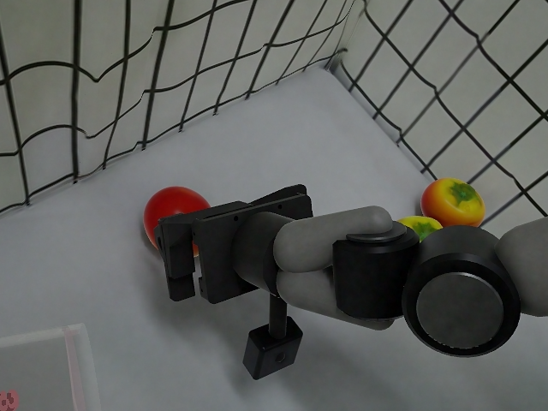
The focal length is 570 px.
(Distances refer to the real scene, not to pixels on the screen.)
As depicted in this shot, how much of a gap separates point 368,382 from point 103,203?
1.050 ft

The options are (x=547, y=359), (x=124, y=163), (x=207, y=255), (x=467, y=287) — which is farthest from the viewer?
(x=547, y=359)

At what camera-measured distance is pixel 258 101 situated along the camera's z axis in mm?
712

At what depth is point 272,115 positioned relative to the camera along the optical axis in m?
0.708

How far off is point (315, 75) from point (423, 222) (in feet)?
0.871

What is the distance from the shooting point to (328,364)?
56.0cm

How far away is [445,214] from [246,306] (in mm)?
261

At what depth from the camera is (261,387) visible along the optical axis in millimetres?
526

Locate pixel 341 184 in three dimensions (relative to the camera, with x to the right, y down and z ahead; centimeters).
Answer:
(8.2, -2.6, 68.6)

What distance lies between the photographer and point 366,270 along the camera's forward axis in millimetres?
349

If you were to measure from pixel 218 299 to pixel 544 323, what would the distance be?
1.483 ft

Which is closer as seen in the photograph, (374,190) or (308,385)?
(308,385)

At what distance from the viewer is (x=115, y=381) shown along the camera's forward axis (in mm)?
488

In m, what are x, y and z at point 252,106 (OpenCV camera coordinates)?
(-0.027, -0.123, 0.704)

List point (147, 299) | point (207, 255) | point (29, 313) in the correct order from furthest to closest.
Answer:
point (147, 299), point (29, 313), point (207, 255)

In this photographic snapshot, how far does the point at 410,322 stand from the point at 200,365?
10.08 inches

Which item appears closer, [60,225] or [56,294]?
[56,294]

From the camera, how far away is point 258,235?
0.404 metres

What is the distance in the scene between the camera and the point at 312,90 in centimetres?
75.5

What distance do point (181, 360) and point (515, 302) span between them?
1.034 feet

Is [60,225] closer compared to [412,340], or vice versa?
[60,225]

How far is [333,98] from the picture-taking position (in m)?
0.760

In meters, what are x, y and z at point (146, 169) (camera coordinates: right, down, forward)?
(-0.135, -0.038, 0.607)
